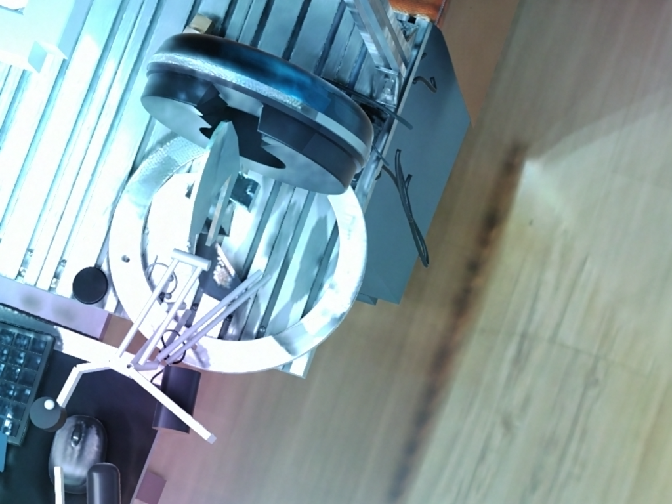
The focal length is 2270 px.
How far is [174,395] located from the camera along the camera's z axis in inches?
92.15

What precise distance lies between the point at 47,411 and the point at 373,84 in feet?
1.688

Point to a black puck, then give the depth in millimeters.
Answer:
(92, 287), 2510 millimeters

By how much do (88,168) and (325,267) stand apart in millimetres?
293

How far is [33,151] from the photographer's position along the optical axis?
2.573 m

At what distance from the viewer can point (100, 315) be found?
2.544 meters

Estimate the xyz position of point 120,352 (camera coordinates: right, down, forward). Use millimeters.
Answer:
(-220, 102, 2313)

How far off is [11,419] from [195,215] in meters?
0.391

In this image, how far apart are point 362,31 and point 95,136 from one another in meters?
0.364

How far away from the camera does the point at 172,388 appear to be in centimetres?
234.3

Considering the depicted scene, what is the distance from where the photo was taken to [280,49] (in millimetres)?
2543

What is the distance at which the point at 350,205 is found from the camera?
2486mm

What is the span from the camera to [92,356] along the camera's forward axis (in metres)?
2.515

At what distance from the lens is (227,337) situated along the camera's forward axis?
2.483 m

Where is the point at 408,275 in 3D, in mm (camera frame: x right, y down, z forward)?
(100, 33, 3132)

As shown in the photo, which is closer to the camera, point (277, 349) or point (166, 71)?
point (166, 71)

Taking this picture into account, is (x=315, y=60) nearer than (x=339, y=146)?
No
